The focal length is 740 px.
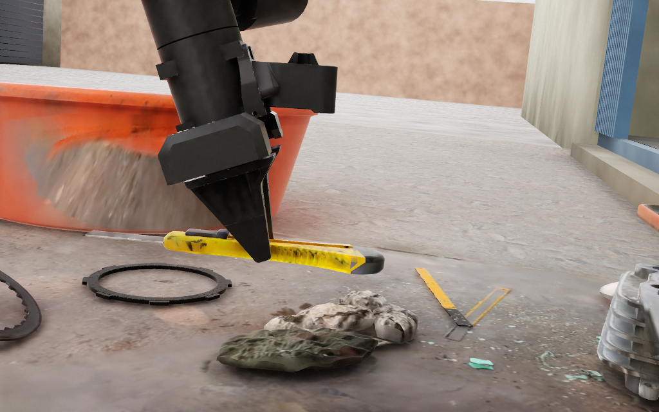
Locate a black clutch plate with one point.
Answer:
[92, 282]

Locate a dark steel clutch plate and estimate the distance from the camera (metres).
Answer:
(8, 335), 0.464 metres

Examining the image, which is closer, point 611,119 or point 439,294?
point 439,294

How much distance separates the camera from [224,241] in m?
0.514

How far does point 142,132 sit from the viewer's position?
2.459 feet

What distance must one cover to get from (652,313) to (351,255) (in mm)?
195

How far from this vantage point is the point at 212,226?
0.834 metres

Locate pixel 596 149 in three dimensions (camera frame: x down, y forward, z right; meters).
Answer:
(-0.170, 2.230, 0.808)

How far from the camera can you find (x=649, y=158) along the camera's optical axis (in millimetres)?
1685

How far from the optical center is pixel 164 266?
26.37 inches

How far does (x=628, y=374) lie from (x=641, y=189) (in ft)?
3.089

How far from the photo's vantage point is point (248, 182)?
483mm

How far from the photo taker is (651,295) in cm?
46.4

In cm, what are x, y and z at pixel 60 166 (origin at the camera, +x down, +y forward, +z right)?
(-4.1, 75.7, -27.6)

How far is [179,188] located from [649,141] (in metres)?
1.744

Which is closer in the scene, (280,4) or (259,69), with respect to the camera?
(259,69)

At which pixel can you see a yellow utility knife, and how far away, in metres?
(364, 259), 0.501 metres

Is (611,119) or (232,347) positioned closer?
(232,347)

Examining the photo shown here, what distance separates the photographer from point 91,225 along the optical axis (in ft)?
2.568

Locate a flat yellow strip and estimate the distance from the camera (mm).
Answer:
(445, 298), 648 mm

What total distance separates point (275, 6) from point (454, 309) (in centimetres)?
28.4
